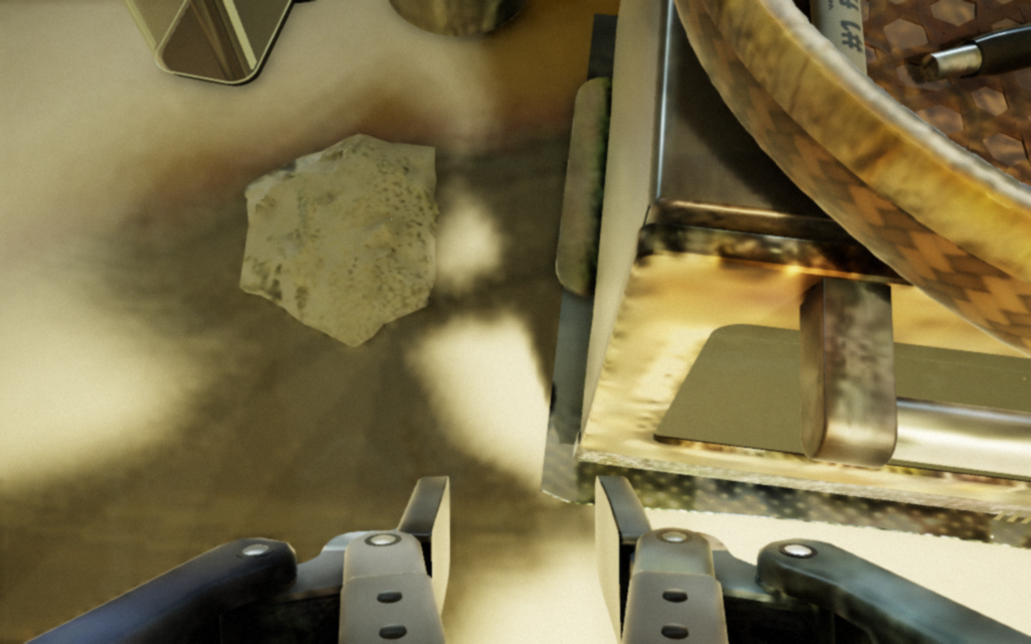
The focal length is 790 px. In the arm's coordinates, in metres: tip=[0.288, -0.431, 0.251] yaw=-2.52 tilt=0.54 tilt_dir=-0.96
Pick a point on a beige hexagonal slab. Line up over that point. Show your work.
Beige hexagonal slab: at (379, 204)
Where the gripper would land: (518, 613)
Error right in the picture ≈ -0.084 m
Error up in the picture ≈ 0.236 m
Picture right, in the arm's axes = (cos(yaw), sin(yaw)) = (cos(-2.52), sin(-2.52)) = (-0.813, -0.582)
Picture up, in the arm's axes = (-sin(yaw), cos(yaw)) = (0.582, -0.813)
Move = error right * picture right + error up * picture up = -0.084 * (-0.813, -0.582) + 0.236 * (0.582, -0.813) = (0.206, -0.143) m
Goal = tip + move = (0.288, -0.431) + (0.206, -0.143) = (0.494, -0.574) m
Length of the move = sqrt(0.206^2 + (-0.143)^2) = 0.251 m
Lined up to begin with (within 0.02 m)? 0.251 >= 0.02, so no
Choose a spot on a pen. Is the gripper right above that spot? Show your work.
Pen: at (960, 61)
Where the gripper would land: (518, 613)
Error right in the picture ≈ 0.106 m
Error up in the picture ≈ 0.104 m
Picture right, in the arm's axes = (cos(yaw), sin(yaw)) = (cos(-2.52), sin(-2.52)) = (-0.813, -0.582)
Picture up, in the arm's axes = (-sin(yaw), cos(yaw)) = (0.582, -0.813)
Move = error right * picture right + error up * picture up = 0.106 * (-0.813, -0.582) + 0.104 * (0.582, -0.813) = (-0.026, -0.146) m
Goal = tip + move = (0.288, -0.431) + (-0.026, -0.146) = (0.262, -0.577) m
Length of the move = sqrt((-0.026)^2 + (-0.146)^2) = 0.148 m
Lined up (within 0.02 m)? 0.148 >= 0.02, so no
